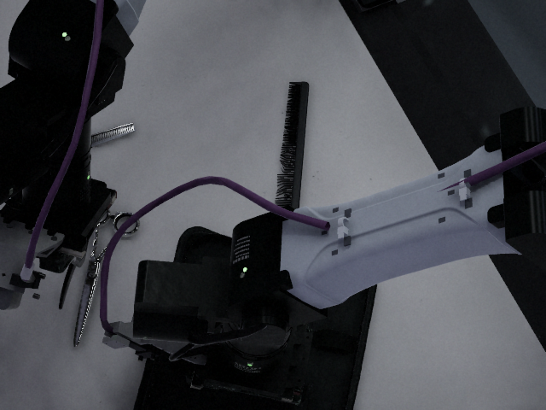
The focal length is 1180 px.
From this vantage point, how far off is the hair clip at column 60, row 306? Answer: 1.08 m
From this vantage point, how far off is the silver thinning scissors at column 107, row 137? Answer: 1.24 m
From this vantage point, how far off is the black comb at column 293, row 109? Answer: 1.26 m
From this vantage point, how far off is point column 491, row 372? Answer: 1.12 m
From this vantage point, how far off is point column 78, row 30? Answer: 0.89 m
